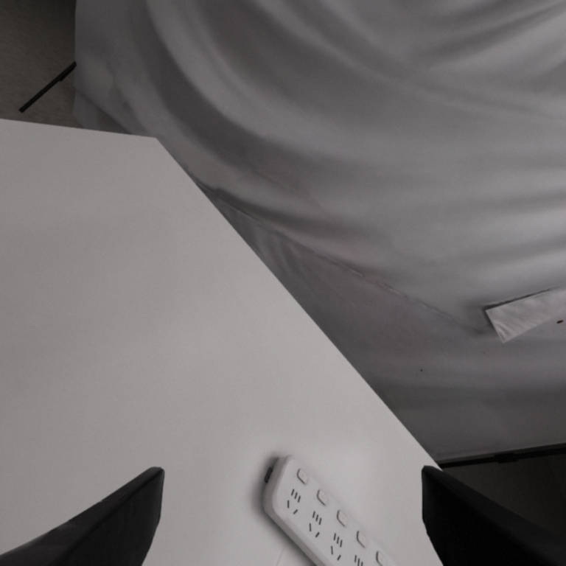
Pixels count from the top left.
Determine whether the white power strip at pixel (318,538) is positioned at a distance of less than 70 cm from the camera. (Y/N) Y
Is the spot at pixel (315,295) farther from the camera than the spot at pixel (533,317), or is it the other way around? spot at pixel (315,295)
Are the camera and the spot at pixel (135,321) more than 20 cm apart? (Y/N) Y
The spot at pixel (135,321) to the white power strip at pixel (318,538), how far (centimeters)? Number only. 37.1
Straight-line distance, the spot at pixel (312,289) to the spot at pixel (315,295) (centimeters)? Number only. 3.7
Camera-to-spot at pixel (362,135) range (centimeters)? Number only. 84.5
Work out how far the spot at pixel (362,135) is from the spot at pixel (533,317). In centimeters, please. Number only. 83.5
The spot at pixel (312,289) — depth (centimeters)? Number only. 121.1
